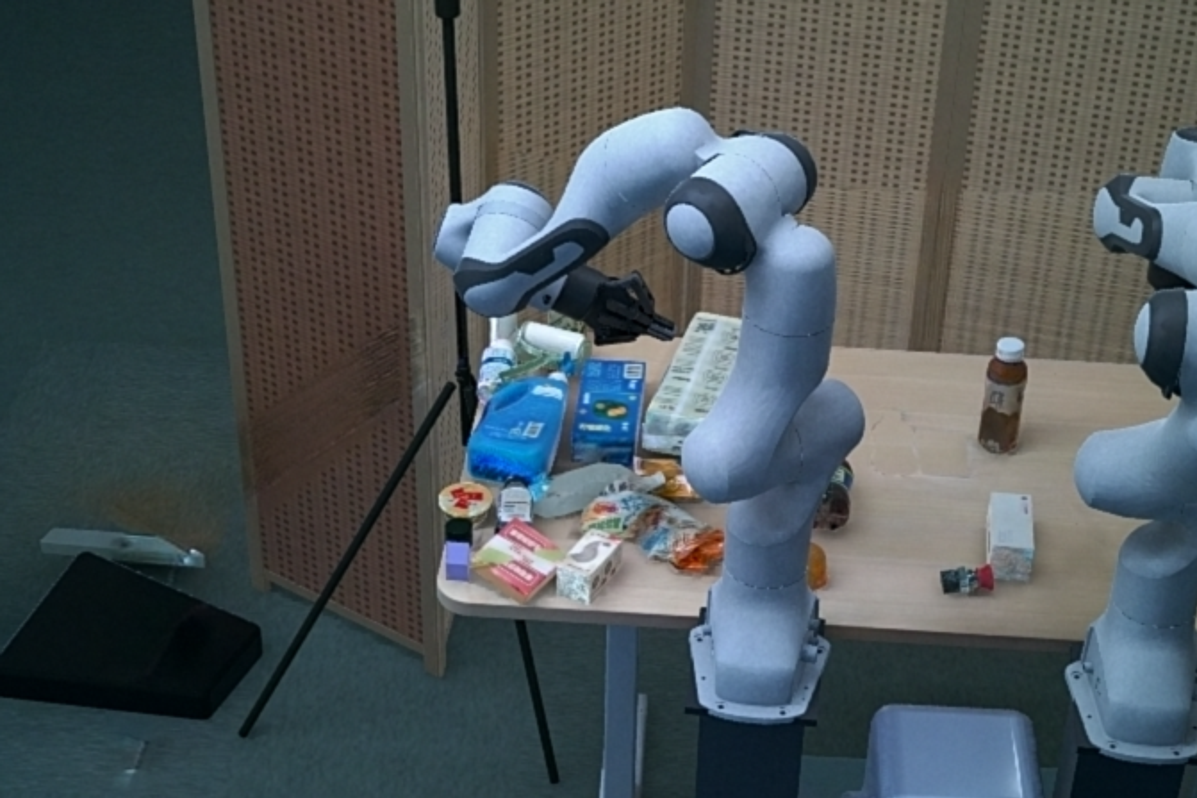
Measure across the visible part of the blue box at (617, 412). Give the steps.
Real size: about 9.8 cm
Edges: (576, 407), (640, 416)
Size in pixels = sqrt((640 - 576)^2 + (416 - 407)^2) = 65 px
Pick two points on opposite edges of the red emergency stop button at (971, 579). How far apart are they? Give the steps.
Real size: about 7.3 cm
Edges: (940, 581), (993, 578)
Size in pixels = sqrt((993 - 940)^2 + (581 - 578)^2) = 53 px
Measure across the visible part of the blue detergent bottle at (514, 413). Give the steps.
Real size: about 11.8 cm
Edges: (485, 406), (561, 424)
Size in pixels = sqrt((561 - 485)^2 + (424 - 406)^2) = 78 px
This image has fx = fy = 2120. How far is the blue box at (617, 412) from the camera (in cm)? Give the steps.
Distance from the camera = focal length * real size / size in pixels = 2120 * 9.8 / 65 = 319.6 cm
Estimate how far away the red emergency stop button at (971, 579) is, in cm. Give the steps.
Distance from the camera = focal length * real size / size in pixels = 2120 * 7.3 / 53 = 292.0 cm
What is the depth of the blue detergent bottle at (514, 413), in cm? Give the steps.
Distance from the camera = focal length * real size / size in pixels = 2120 * 11.8 / 78 = 320.7 cm
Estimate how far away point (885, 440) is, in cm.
324.2
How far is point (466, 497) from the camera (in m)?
3.030
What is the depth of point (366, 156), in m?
3.340
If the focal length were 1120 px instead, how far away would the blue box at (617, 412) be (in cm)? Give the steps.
Distance from the camera = focal length * real size / size in pixels = 1120 * 9.8 / 65 = 168.9 cm
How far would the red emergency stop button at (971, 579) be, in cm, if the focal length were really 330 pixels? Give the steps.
Distance from the camera = focal length * real size / size in pixels = 330 * 7.3 / 53 = 45.5 cm
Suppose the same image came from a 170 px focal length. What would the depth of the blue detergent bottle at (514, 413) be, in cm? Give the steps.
Distance from the camera = focal length * real size / size in pixels = 170 * 11.8 / 78 = 25.7 cm
